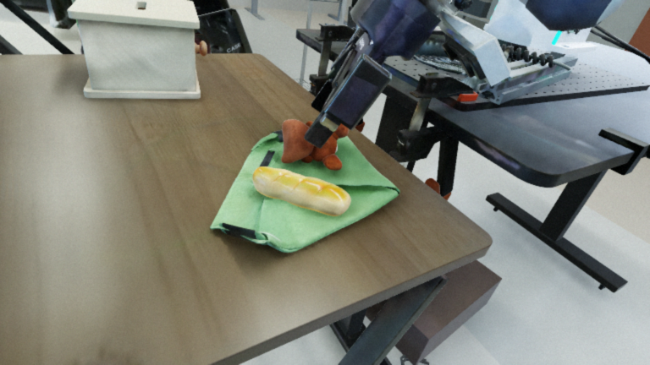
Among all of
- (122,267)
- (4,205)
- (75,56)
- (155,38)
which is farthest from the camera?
(75,56)

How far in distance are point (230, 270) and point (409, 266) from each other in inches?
6.03

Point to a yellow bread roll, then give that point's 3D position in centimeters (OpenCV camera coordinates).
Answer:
(300, 189), at (-2.4, 0.7, 34.5)

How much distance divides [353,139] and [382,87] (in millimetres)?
201

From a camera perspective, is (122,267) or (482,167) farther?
(482,167)

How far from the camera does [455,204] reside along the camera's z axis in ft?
5.712

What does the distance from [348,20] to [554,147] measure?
56.3 cm

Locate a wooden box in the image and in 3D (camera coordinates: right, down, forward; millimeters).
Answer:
(130, 37), at (-254, -190, 476)

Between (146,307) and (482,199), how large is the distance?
1815 mm

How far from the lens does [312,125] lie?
36.0 cm

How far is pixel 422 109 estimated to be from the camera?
0.484m

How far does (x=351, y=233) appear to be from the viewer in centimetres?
34.7

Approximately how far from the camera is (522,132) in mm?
465

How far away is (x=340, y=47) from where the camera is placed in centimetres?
69.7

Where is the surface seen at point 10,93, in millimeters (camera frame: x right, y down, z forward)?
(-411, -117, 475)

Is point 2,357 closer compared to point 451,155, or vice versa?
point 2,357

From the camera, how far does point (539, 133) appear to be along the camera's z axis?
47.1 centimetres

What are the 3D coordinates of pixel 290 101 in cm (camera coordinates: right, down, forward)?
(-5.6, -13.2, 59.3)

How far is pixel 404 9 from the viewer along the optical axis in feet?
1.019
